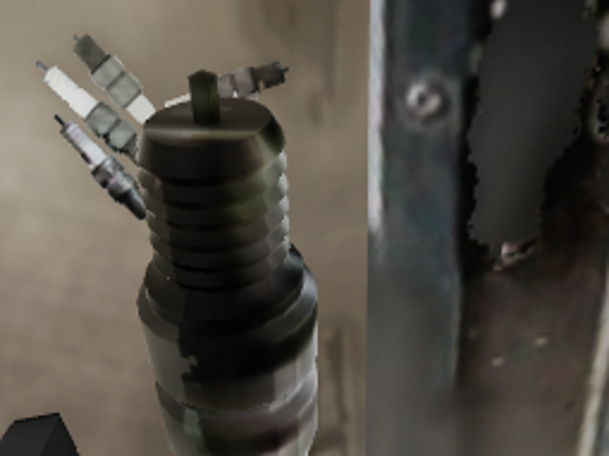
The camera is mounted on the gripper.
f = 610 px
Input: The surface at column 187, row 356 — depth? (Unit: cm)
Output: Looks like 5.5 cm.
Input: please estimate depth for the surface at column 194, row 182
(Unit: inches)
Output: The depth is 1.9 in.
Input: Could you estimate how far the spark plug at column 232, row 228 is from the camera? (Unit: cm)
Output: That's 5.1 cm.
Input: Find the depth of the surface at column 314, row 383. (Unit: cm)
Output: It's about 6.6 cm away.
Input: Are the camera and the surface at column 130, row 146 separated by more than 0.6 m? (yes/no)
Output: no
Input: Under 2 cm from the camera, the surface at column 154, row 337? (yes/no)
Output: no
